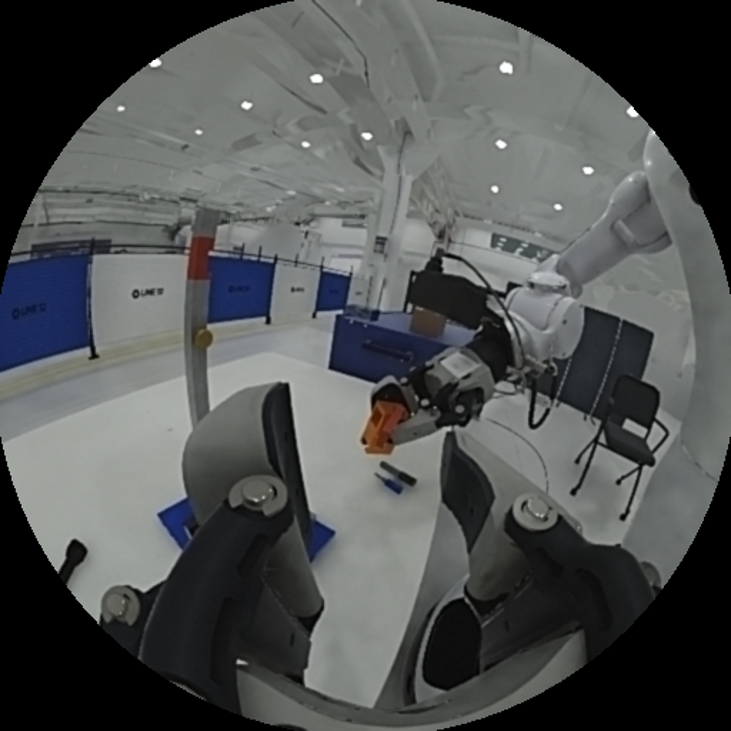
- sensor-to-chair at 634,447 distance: 912 mm
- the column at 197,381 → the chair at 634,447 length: 2043 mm
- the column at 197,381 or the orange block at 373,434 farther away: the orange block
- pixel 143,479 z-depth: 216 mm
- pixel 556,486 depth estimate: 1307 mm
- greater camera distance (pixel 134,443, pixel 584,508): pixel 584,508
